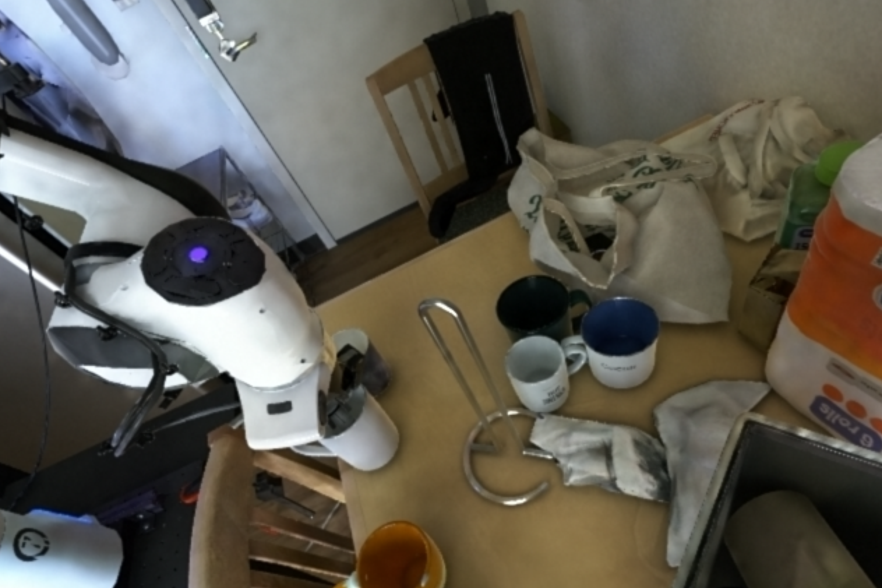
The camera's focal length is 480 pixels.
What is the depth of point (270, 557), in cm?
65.1
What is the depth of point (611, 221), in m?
0.721
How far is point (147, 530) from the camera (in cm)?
71.0
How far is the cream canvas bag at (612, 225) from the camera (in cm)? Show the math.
True span ≈ 35.5 cm
Endpoints: (515, 214), (724, 239)
Span in the image = √((724 − 515)² + (239 − 214)²) = 210 px
Distance from the camera = focal length × true span / span in the image = 480 × 35.5 / 210 = 81.1 cm
